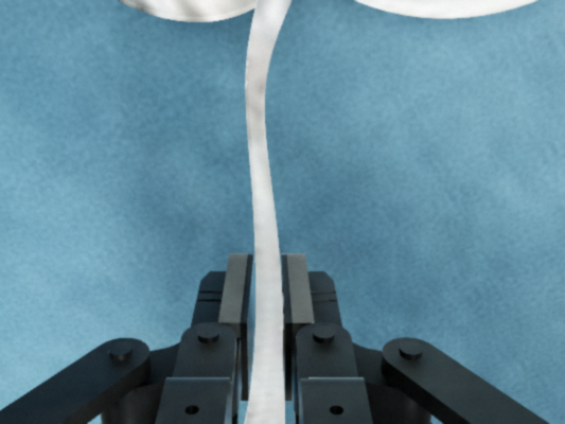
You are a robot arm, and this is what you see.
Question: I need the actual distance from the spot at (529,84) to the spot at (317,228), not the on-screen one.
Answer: about 9.3 cm

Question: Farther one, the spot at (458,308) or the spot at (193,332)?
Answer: the spot at (458,308)

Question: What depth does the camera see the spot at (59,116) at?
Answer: about 26.5 cm

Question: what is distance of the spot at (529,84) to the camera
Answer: about 26.5 cm

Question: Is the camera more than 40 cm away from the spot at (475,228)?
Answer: nope

